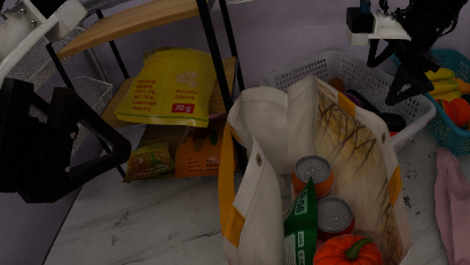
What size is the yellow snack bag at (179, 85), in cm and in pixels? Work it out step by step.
True size ≈ 14.6 cm
Edge pixels: (131, 83), (213, 88)
Size in the image = sqrt((213 - 131)^2 + (88 - 83)^2) = 82 px
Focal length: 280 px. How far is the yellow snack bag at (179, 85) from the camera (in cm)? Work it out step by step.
Depth = focal length * true size / size in the image = 280 * 14.6 / 82 = 49.9 cm
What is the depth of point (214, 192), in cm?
55.9
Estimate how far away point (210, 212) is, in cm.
52.5
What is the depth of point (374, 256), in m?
0.21
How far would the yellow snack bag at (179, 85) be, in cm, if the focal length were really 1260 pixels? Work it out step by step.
Depth = focal length * true size / size in the image = 1260 * 14.6 / 82 = 224.3 cm
